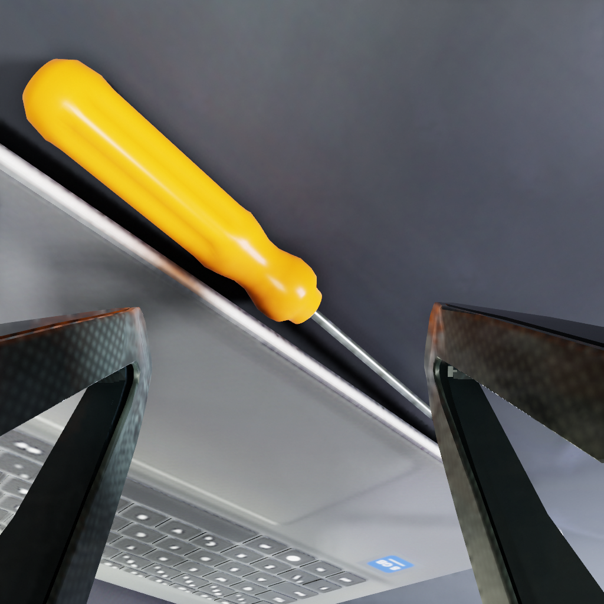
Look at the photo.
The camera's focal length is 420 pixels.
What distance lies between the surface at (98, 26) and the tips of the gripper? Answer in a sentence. Measured from the fingertips, the surface at (98, 26) is 8.4 cm away.
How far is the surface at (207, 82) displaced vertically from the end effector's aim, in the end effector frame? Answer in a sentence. In the gripper's frame, the surface at (207, 82)'s up/down displacement from the approach line is 4.6 cm up.
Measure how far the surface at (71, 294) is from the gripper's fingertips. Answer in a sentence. The Euclidean distance from the gripper fingertips to the surface at (71, 294) is 6.6 cm.
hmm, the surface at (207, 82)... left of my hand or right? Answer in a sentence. The side of the gripper that the surface at (207, 82) is on is the left.
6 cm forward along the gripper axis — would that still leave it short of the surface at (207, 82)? nope
